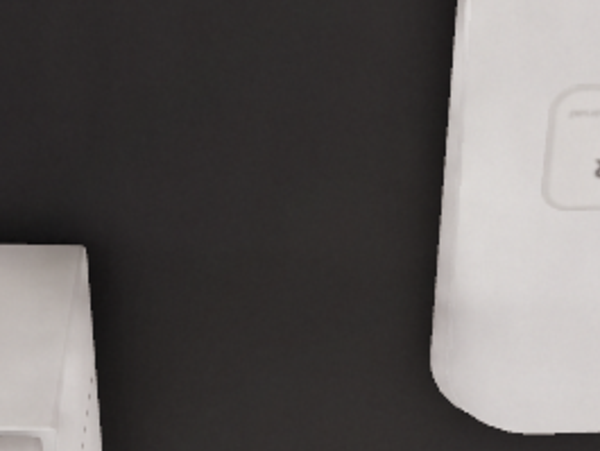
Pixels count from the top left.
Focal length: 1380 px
- Depth of pixel (x=252, y=363) from the viewer? No need to be exact.
- Roughly 22 cm.
- Give me the depth of pixel (x=180, y=191). No need to be exact.
- Roughly 20 cm.
- what is distance of pixel (x=340, y=94) to the camera
No need to be exact.
- Roughly 19 cm.
- Estimate the distance between the camera and pixel (x=236, y=214). No need to be exact.
- Roughly 20 cm.
- Quick one: depth of pixel (x=580, y=60)? No need to be exact.
- Roughly 18 cm.
